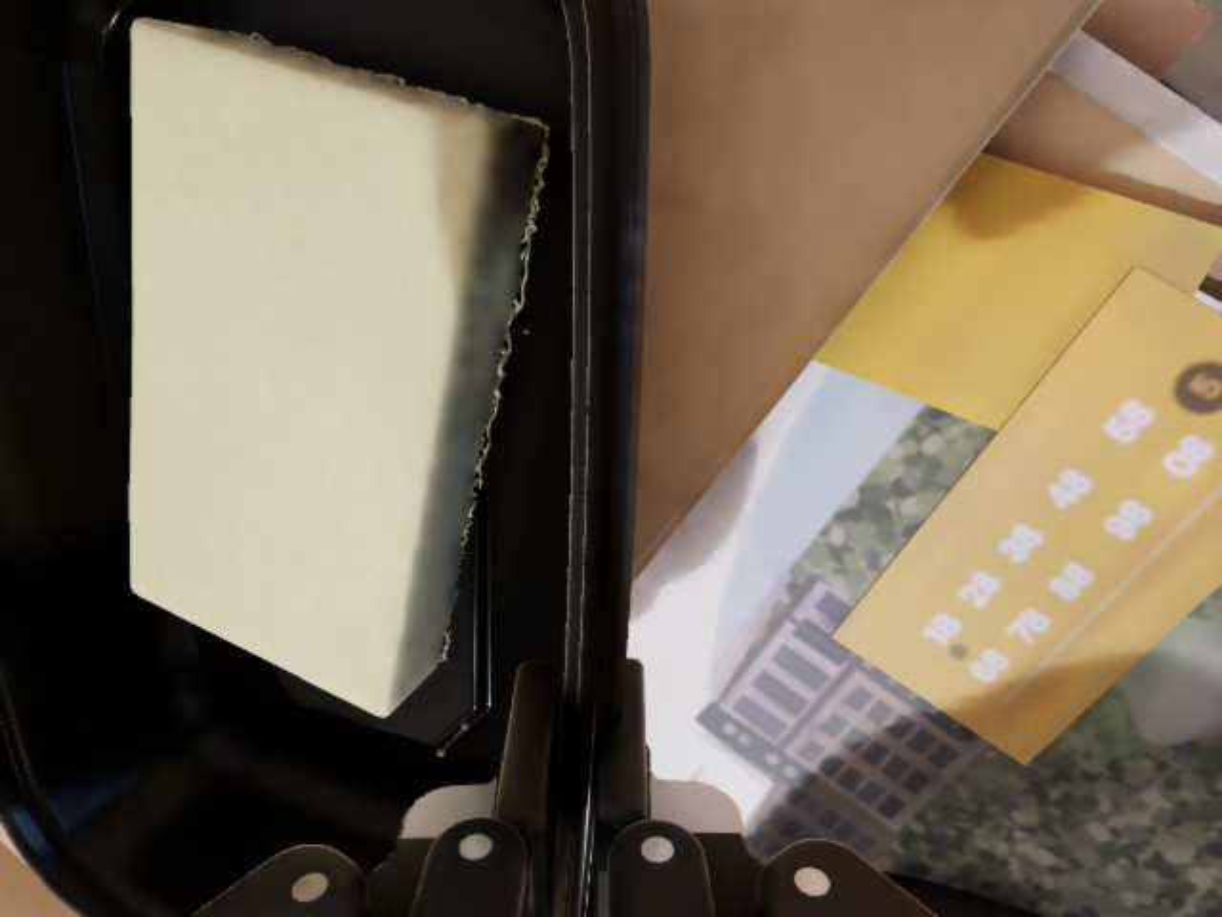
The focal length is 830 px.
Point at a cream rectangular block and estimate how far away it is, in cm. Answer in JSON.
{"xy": [319, 329], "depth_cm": 13.9}
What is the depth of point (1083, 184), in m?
0.15
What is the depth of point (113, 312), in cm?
18.2
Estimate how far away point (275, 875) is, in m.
0.10
